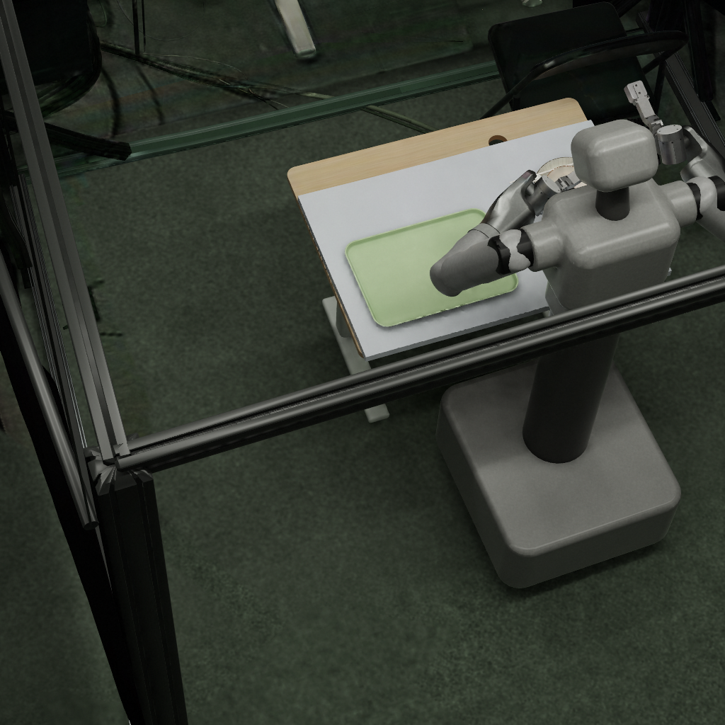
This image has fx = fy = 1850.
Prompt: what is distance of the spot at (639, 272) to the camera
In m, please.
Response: 3.93 metres

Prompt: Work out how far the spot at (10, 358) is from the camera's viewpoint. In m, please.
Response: 3.23 metres

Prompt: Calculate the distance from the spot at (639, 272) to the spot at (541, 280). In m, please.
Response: 0.59 metres

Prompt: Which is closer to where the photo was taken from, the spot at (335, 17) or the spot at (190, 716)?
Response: the spot at (190, 716)

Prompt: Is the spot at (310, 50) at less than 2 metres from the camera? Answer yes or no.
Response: no

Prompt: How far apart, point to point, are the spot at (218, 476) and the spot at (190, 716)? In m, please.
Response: 0.67 metres

